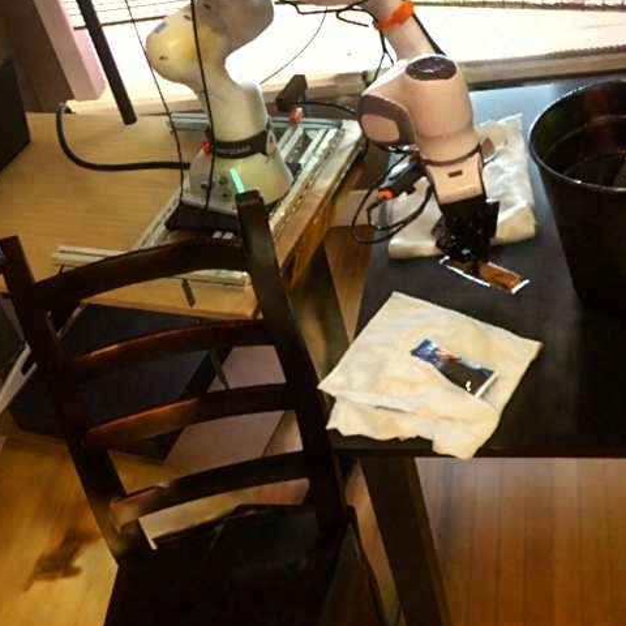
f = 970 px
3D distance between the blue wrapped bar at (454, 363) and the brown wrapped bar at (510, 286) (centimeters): 17
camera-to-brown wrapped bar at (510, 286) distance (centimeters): 148
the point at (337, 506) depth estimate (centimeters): 164
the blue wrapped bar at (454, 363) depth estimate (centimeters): 141
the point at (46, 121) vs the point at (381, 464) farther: point at (46, 121)
